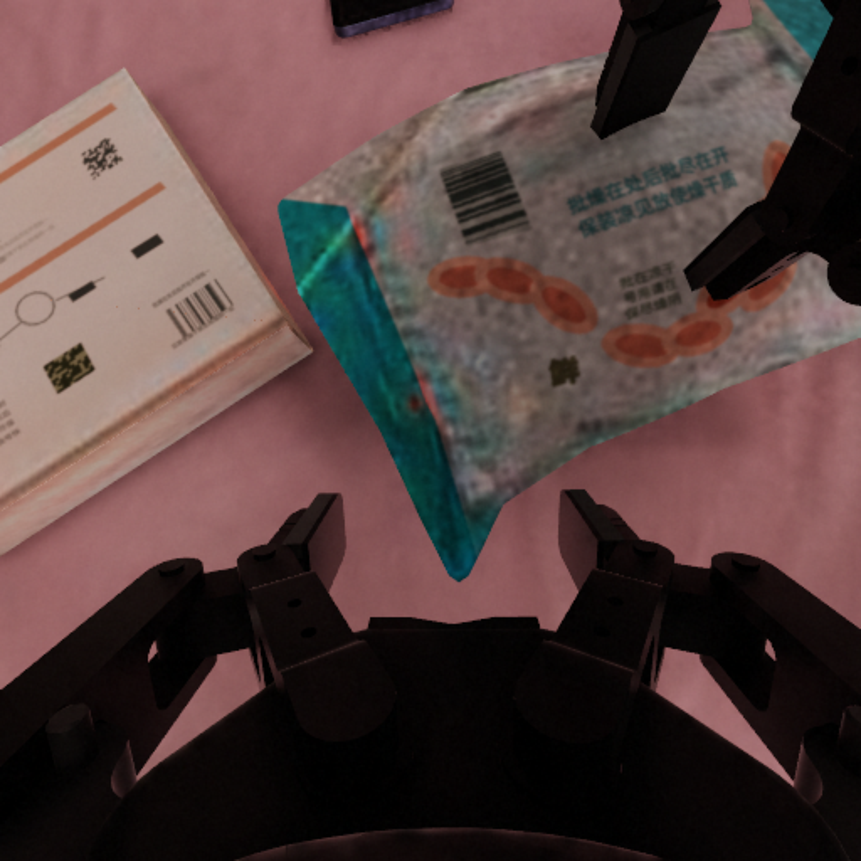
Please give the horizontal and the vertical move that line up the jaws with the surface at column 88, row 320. left 0.174 metres, up 0.061 metres
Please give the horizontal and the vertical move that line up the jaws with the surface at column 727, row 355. right 0.083 metres, up 0.052 metres
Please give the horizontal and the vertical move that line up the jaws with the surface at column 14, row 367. left 0.208 metres, up 0.039 metres
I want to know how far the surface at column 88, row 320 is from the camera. around 0.226 metres
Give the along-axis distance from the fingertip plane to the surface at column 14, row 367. around 0.077 metres
